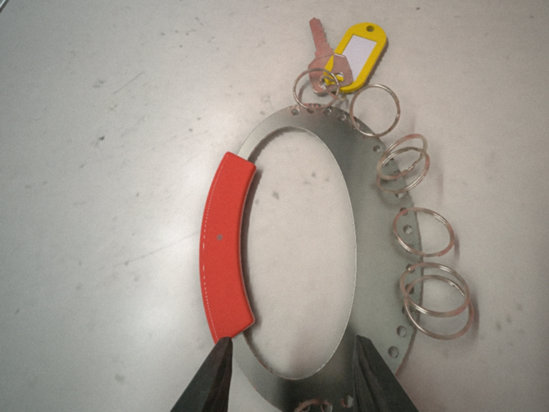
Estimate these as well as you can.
Prompt: Teleop check — nudging the hand 2 inches forward, would it still be short of the key at (352, 55)?
Response: Yes

Prompt: Is moving up or moving down in the wrist cam view what aims the gripper at the key at (352, 55)? Tell me briefly.
Response: Up, in the image.

Prompt: gripper to the point at (78, 67) move?? left right up down fwd back
Tell me briefly.
Response: Should be 5.1 inches to the left, 2.8 inches up and 5.3 inches forward.

